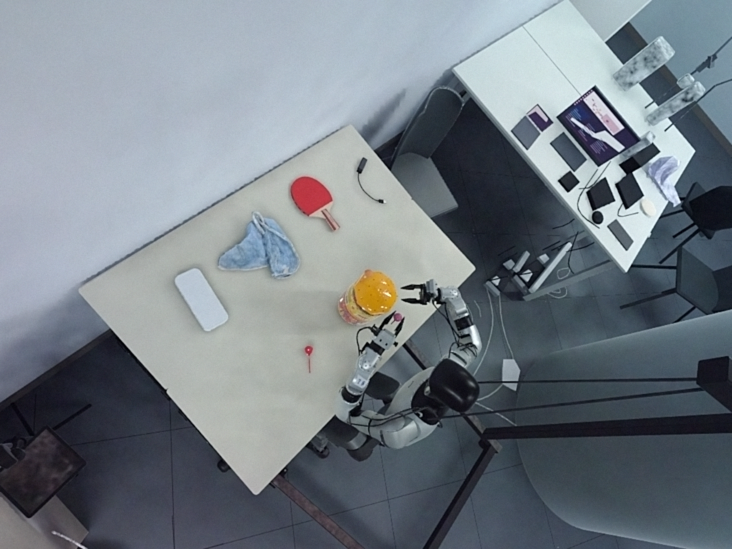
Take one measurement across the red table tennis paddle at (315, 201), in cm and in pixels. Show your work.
True span ~ 22.7 cm
Edge pixels: (294, 180), (336, 222)
Span in the image = sqrt((336 - 294)**2 + (222 - 180)**2) = 59 px
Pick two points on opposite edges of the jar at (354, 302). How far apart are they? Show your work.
True span ~ 13.9 cm
Edge pixels: (346, 289), (367, 322)
Span in the image = sqrt((367 - 346)**2 + (322 - 289)**2) = 39 px
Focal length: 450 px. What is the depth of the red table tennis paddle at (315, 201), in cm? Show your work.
Depth = focal length * true span / span in the image = 450 * 22.7 / 59 = 173.1 cm
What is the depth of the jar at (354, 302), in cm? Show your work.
Depth = focal length * true span / span in the image = 450 * 13.9 / 39 = 160.4 cm
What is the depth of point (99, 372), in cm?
195.7
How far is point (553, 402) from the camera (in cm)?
254.7
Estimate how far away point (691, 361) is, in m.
1.957
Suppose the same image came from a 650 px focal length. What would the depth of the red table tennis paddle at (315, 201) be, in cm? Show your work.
Depth = focal length * true span / span in the image = 650 * 22.7 / 59 = 250.1 cm
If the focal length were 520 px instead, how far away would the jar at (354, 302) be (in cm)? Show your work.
Depth = focal length * true span / span in the image = 520 * 13.9 / 39 = 185.3 cm
